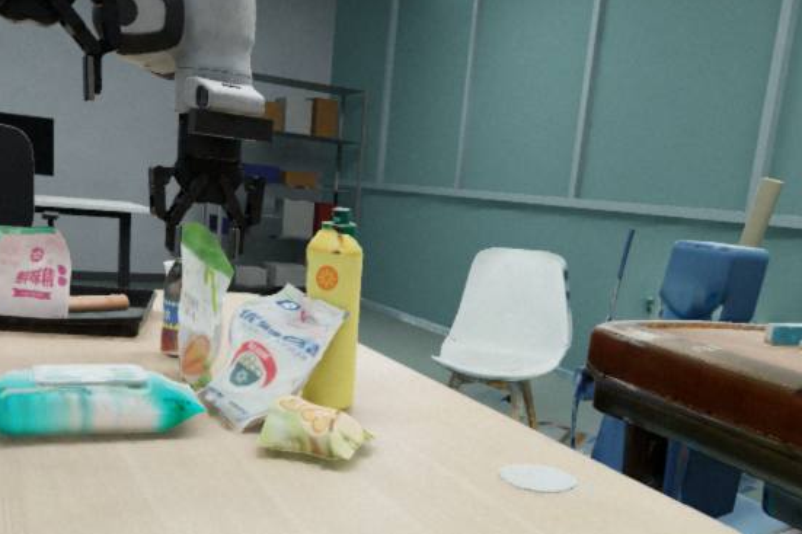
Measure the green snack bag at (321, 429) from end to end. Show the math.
Actual size ≈ 11.1 cm
Edge pixels: (265, 419), (375, 439)
Size in pixels = √((375 − 265)² + (439 − 419)²) = 112 px
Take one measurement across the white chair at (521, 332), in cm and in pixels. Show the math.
Actual size ≈ 46.0 cm
Edge pixels: (460, 305), (567, 352)
Size in pixels = √((567 − 460)² + (352 − 305)²) = 117 px
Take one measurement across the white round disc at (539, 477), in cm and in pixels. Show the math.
Actual size ≈ 7.5 cm
Edge pixels: (497, 473), (576, 482)
Size in pixels = √((576 − 497)² + (482 − 473)²) = 80 px
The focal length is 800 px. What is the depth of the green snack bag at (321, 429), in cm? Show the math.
Depth = focal length × actual size / size in pixels = 800 × 11.1 / 112 = 79.3 cm
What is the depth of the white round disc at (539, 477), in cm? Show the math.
Depth = focal length × actual size / size in pixels = 800 × 7.5 / 80 = 75.0 cm
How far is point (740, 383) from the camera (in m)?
1.279
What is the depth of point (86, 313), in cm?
136.3
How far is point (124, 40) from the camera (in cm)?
88.9
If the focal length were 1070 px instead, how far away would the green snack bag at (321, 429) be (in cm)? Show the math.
Depth = focal length × actual size / size in pixels = 1070 × 11.1 / 112 = 106.0 cm
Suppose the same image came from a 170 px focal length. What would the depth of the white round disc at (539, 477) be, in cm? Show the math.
Depth = focal length × actual size / size in pixels = 170 × 7.5 / 80 = 15.9 cm
